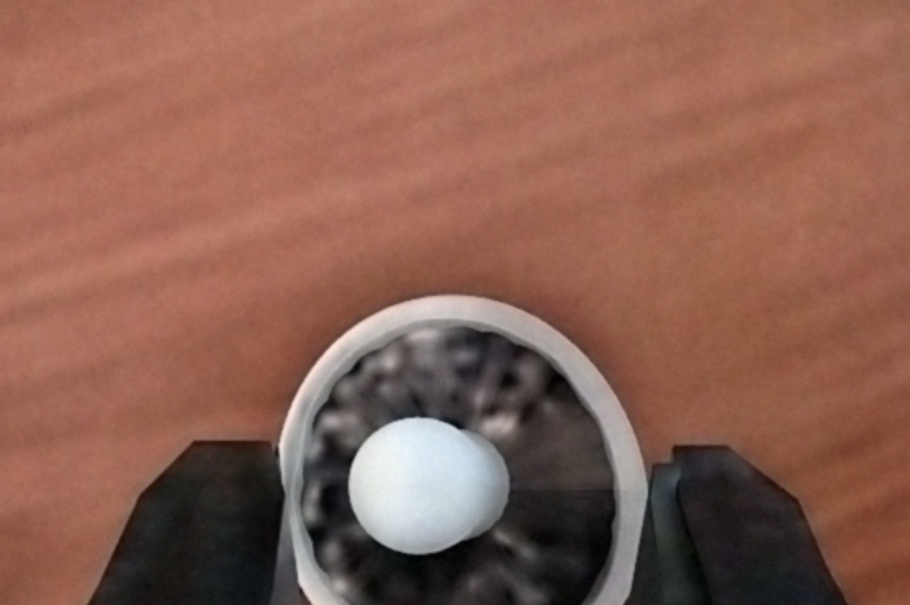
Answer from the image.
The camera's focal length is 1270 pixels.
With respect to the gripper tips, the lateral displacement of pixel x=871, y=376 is six centimetres to the right.
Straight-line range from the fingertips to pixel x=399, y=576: three centimetres.
